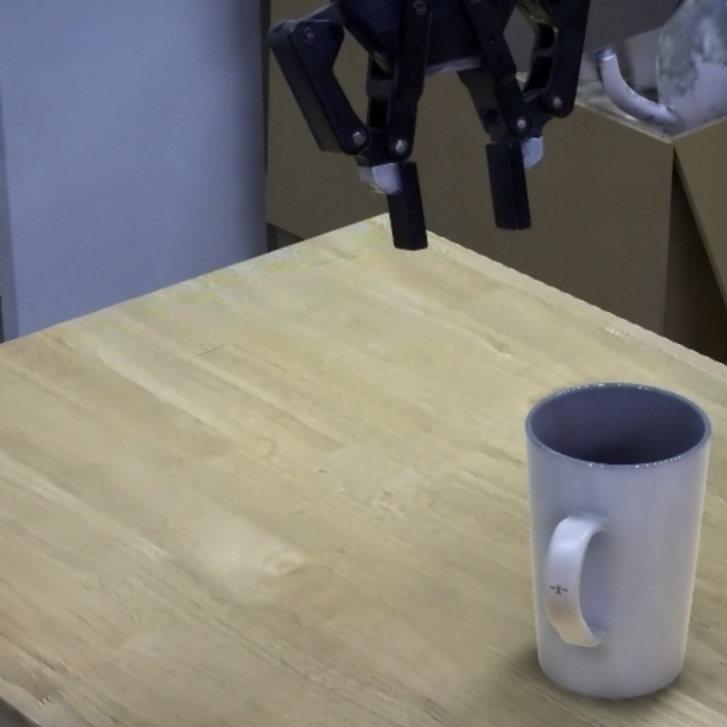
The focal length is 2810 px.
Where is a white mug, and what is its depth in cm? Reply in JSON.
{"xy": [644, 538], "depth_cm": 126.2}
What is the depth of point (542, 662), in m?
1.324
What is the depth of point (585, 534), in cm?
123.5
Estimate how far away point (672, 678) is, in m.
1.318
